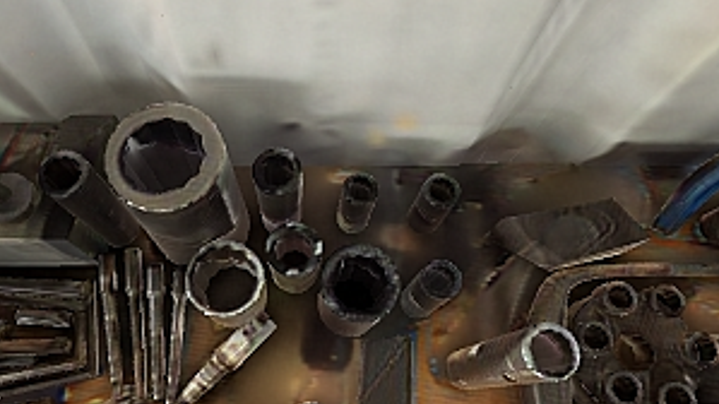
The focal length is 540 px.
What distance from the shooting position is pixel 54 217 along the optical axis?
223 mm

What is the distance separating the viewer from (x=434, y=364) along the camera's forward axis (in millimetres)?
266

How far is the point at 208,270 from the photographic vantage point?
249 millimetres

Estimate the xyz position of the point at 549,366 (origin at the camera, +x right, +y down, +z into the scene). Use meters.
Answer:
(0.062, 0.056, 0.191)

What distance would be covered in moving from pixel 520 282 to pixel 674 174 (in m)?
0.11

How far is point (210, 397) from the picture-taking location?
248mm

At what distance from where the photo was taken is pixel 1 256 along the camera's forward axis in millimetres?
241

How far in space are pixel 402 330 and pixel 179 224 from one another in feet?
0.41

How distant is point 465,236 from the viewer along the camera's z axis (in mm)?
292

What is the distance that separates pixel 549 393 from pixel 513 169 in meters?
0.12

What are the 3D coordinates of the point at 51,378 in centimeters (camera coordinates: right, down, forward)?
(-14.6, 8.4, 23.8)

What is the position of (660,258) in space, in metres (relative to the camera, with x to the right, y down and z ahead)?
(0.150, 0.030, 0.299)

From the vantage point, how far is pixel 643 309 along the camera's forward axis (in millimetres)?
269

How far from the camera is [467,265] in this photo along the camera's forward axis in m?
0.29

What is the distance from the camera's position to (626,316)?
267 millimetres
